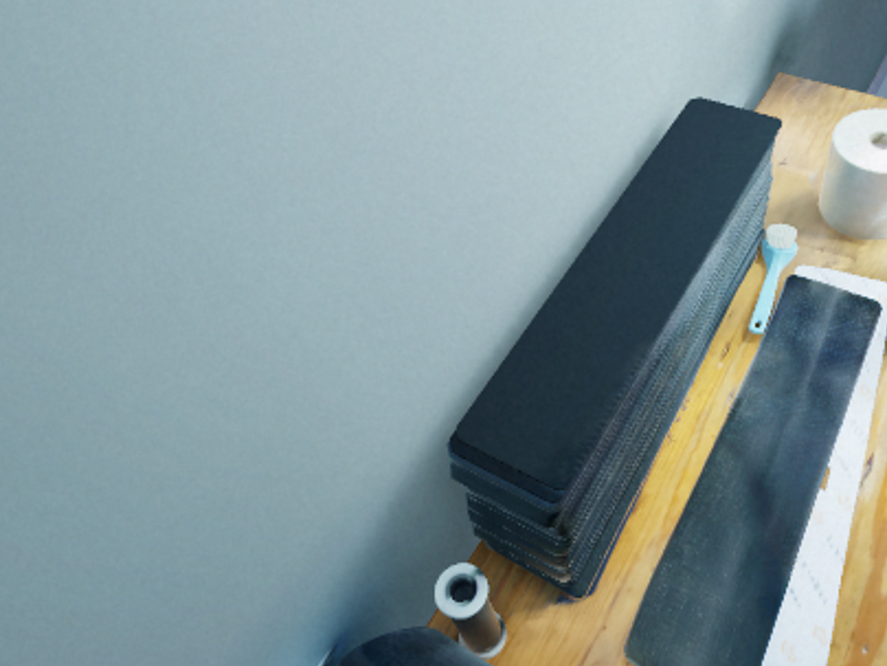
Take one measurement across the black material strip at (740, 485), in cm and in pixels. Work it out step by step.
Actual size ≈ 10.1 cm
Opposite edges: (700, 472), (812, 510)
Size in pixels = √((812 - 700)² + (510 - 472)²) = 118 px
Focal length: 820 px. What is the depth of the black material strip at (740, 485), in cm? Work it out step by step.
Distance = focal length · actual size / size in pixels = 820 · 10.1 / 118 = 70.2 cm
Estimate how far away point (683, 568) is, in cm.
70.3
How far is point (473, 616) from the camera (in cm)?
60.9
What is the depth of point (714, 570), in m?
0.699
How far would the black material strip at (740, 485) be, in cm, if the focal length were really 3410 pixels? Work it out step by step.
Distance = focal length · actual size / size in pixels = 3410 · 10.1 / 118 = 291.9 cm
